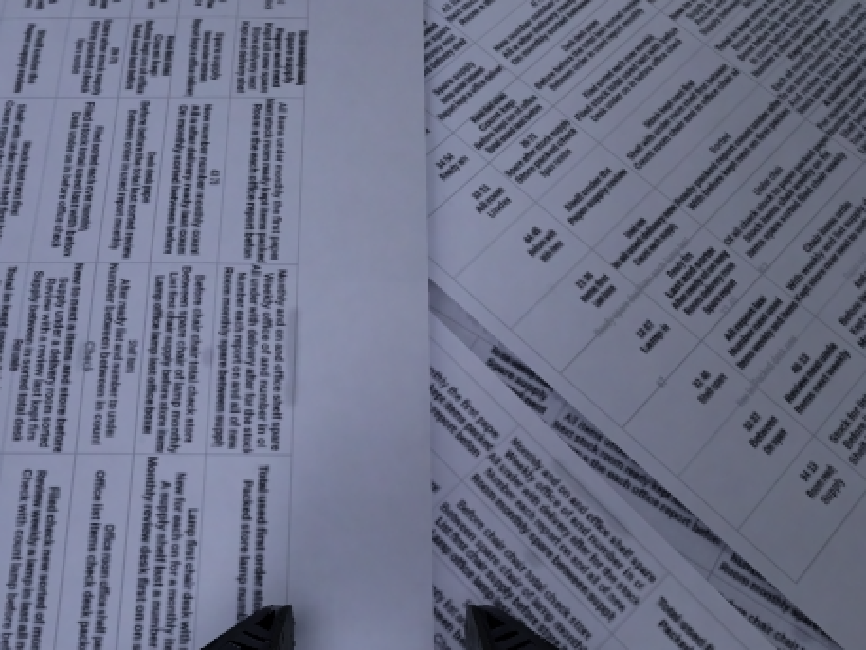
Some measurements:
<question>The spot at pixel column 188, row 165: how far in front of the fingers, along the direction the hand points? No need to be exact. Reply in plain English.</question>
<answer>In the pointing direction, the distance still to close between the jaws and the spot at pixel column 188, row 165 is 8 cm.</answer>
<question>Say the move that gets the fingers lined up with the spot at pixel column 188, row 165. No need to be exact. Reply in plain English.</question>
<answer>Aligning the claw with the spot at pixel column 188, row 165 in the gripper's frame takes 4 cm left and 7 cm up.</answer>
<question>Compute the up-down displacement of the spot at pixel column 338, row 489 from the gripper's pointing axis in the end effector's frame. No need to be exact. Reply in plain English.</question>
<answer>In end-effector coordinates, the vertical delta from the gripper's pointing axis to the spot at pixel column 338, row 489 is 1 cm up.</answer>
